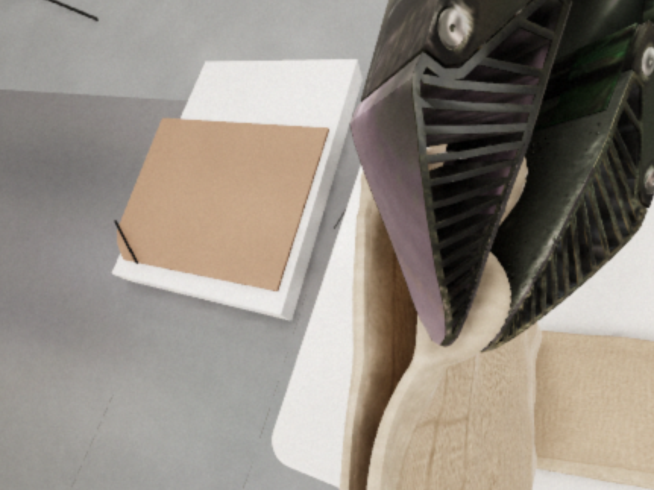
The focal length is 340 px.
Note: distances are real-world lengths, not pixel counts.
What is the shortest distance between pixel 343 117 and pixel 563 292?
5.503ft

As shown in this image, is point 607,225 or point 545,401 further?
point 545,401

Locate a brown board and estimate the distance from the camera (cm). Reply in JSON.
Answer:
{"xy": [185, 205], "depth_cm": 167.8}

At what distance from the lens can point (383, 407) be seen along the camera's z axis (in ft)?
0.311

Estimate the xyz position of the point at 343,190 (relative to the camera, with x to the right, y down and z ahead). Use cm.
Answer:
(8.2, -20.4, 158.9)

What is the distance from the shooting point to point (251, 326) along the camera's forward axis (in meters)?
1.440

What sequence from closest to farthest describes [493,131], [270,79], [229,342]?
[493,131] → [229,342] → [270,79]

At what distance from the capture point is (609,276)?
1.320 ft

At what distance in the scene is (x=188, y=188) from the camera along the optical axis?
1716mm

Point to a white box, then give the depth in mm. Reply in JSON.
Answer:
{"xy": [298, 96], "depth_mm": 1765}

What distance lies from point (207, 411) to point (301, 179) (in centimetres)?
104.4

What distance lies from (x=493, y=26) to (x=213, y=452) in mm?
1553

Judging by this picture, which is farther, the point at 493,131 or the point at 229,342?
the point at 229,342

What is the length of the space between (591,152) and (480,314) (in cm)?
4.2

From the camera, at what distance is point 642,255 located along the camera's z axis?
401 mm

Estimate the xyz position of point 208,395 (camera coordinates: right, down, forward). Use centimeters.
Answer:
(-49.7, 65.2, 136.4)

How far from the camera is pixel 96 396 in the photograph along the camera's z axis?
1.545 metres

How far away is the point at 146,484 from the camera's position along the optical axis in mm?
1277

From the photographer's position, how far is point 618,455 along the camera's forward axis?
30.5cm
